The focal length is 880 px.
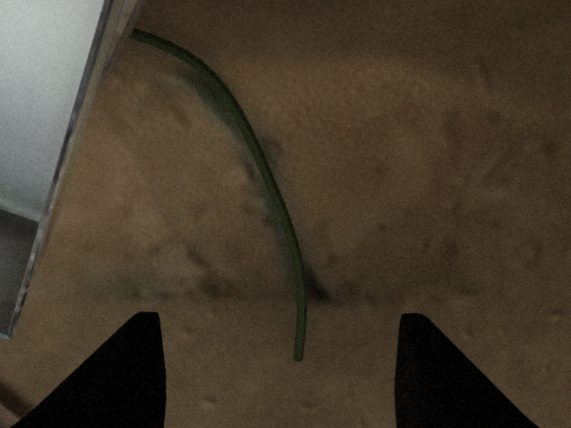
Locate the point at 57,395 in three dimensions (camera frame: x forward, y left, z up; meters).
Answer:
(0.086, 0.023, -0.018)

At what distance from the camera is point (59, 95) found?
23.5cm

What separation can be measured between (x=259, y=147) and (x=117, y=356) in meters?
0.23

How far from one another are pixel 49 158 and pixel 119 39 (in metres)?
0.04

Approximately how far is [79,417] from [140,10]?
16.7cm

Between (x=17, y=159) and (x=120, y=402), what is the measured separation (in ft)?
0.56

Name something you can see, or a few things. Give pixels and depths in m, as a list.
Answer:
- green wire (266, 170): 0.322 m

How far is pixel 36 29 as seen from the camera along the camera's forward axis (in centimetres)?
22.5

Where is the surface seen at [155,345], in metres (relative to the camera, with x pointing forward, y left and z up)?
(0.111, 0.016, -0.017)

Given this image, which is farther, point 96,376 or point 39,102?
point 39,102

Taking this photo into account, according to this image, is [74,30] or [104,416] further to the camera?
[74,30]

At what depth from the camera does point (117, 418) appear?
0.09 metres

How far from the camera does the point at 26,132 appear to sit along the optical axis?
0.24 m

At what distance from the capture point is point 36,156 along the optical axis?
24.5 cm

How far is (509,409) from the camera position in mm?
84

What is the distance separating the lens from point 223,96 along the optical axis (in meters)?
0.31

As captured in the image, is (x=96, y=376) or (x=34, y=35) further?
(x=34, y=35)

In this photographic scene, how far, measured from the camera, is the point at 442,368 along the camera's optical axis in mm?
93
